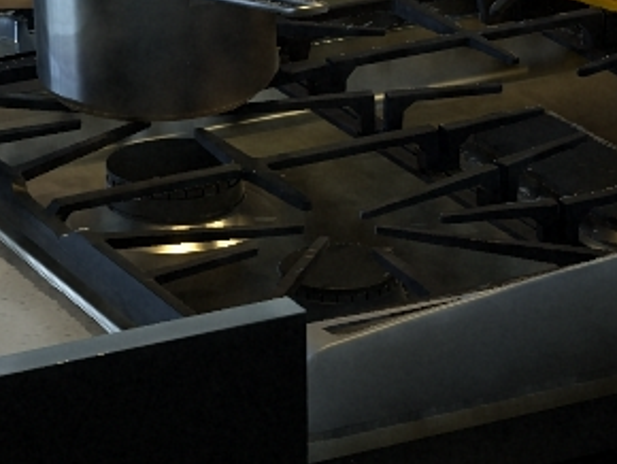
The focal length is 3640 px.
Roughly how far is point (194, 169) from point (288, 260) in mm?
193

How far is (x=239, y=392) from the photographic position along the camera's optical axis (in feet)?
6.248

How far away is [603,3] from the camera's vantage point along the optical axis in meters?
2.545

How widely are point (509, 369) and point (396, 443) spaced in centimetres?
9.1

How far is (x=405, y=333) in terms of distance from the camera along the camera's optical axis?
6.529 feet

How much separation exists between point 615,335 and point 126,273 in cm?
28.6

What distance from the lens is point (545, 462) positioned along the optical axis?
2.057 meters

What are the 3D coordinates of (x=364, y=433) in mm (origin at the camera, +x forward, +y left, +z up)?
(1985, -31, -110)

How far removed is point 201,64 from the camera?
91.48 inches

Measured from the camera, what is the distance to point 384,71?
8.550 ft

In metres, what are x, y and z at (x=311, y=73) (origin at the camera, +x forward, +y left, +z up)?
(2.441, -0.002, 0.106)

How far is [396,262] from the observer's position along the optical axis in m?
2.119

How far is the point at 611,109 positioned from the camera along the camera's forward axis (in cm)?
258.4

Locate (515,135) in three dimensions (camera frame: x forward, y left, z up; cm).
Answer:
(244.5, -13.9, 6.5)

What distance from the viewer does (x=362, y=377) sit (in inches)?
78.21

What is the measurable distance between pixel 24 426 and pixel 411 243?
1.815 ft

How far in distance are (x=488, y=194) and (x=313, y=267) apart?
5.43 inches

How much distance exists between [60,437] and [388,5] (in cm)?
78.3
